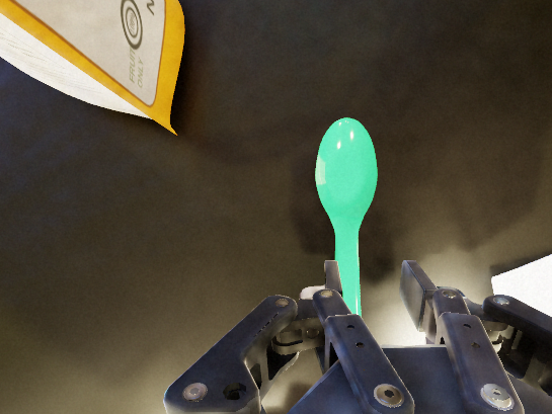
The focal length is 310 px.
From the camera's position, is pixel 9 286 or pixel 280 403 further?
pixel 9 286

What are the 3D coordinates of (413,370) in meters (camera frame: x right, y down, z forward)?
(0.040, 0.047, 0.072)

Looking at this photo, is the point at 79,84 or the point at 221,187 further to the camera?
the point at 221,187

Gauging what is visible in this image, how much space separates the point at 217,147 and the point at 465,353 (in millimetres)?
162

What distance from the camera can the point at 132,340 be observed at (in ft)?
0.60

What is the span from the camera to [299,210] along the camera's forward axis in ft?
0.60

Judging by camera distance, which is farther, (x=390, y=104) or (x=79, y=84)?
(x=390, y=104)

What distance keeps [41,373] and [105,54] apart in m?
0.18

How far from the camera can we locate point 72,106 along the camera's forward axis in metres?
0.20

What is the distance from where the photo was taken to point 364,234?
17.5 cm

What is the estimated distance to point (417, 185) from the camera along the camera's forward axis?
0.17m

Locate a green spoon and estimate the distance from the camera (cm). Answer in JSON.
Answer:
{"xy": [350, 200], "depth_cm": 17.6}

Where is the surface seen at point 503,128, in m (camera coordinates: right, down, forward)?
(0.137, -0.042, 0.174)

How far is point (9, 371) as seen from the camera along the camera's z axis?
18.9 cm

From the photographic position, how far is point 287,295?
175mm

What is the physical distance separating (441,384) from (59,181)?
215 mm

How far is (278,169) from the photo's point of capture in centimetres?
18.6

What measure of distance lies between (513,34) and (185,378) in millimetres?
236
